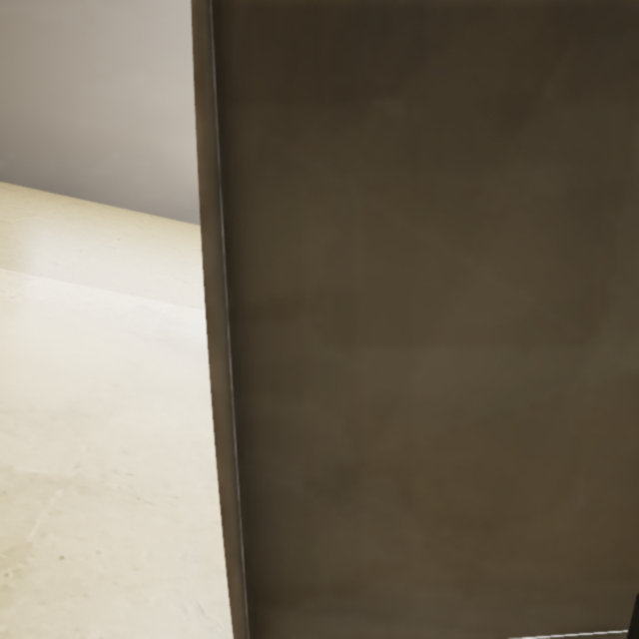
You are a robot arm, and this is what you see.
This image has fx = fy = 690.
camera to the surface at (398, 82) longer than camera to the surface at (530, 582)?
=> no
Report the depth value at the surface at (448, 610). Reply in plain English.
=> The image puts the surface at (448, 610) at a depth of 198 mm.
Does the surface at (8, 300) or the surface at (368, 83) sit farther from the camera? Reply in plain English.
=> Of the two, the surface at (8, 300) and the surface at (368, 83), the farther is the surface at (8, 300).
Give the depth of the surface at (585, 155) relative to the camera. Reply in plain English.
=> From the viewpoint of this photo, the surface at (585, 155) is 159 mm away.
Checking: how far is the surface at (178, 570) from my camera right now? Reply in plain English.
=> The surface at (178, 570) sits 634 mm from the camera.
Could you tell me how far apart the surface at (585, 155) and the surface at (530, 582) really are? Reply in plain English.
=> A straight line from the surface at (585, 155) to the surface at (530, 582) would be 119 mm long.
